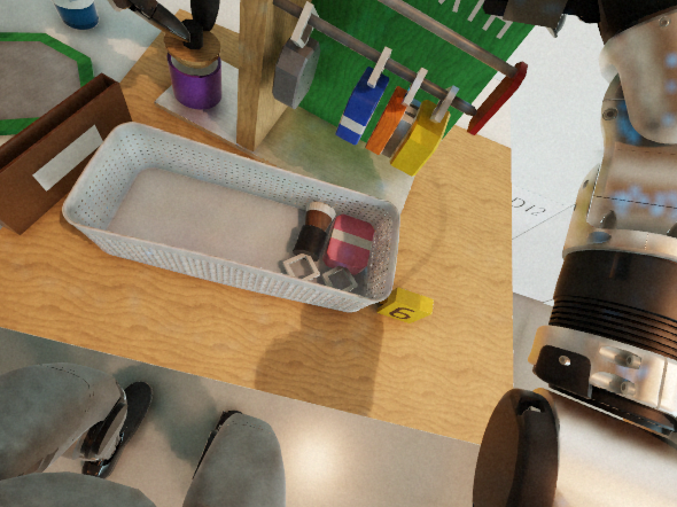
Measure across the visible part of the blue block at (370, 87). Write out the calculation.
Actual size ≈ 7.8 cm
Opposite edges: (344, 139), (390, 48)
Size in the image = √((390 − 344)² + (139 − 48)²) = 102 px
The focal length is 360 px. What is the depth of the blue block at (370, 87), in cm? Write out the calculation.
Depth = focal length × actual size / size in the image = 360 × 7.8 / 102 = 27.5 cm
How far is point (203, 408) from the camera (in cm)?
91.0
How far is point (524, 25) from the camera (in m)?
0.27
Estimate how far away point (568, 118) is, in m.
0.65
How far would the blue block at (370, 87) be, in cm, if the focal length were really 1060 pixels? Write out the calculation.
Depth = focal length × actual size / size in the image = 1060 × 7.8 / 102 = 81.1 cm
